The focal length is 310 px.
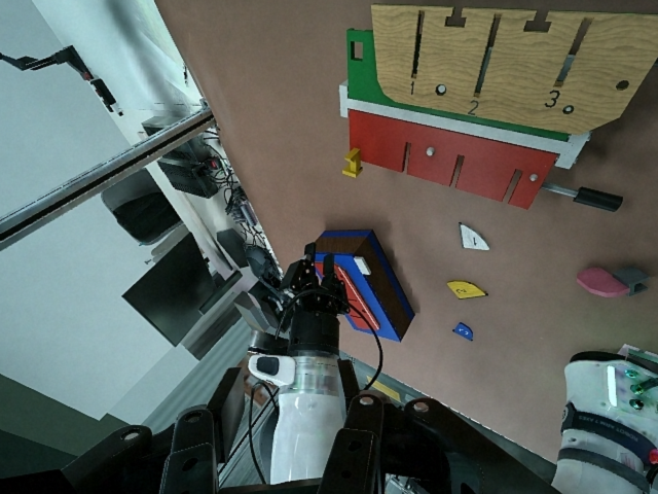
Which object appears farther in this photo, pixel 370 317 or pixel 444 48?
pixel 370 317

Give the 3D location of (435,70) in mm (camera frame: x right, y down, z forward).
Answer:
(126, -209, 361)

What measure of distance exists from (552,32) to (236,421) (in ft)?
1.316

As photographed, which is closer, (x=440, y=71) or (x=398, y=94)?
(x=440, y=71)

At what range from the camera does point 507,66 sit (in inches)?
12.61

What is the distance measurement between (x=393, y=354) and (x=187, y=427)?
1.205 m

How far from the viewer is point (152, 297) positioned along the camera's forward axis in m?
1.150

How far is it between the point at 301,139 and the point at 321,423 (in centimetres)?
57.3

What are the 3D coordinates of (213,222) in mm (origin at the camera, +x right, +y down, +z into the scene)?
(-527, -110, 1392)

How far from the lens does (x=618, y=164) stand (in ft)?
1.326

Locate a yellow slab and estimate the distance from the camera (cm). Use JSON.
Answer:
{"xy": [470, 287], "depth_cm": 70.7}

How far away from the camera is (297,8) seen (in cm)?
50.8

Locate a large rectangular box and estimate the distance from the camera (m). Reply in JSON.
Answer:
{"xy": [390, 311], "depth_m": 0.830}

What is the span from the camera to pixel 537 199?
0.494 meters

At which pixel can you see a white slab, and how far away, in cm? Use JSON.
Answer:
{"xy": [470, 242], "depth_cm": 62.0}

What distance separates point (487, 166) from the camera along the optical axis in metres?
0.409

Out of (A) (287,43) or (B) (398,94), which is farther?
(A) (287,43)

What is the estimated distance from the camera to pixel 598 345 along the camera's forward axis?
2.023 ft

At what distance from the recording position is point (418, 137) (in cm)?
43.8

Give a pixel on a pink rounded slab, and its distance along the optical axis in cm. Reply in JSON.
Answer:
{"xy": [606, 287], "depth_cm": 47.9}

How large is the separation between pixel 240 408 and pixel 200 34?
2.583 ft
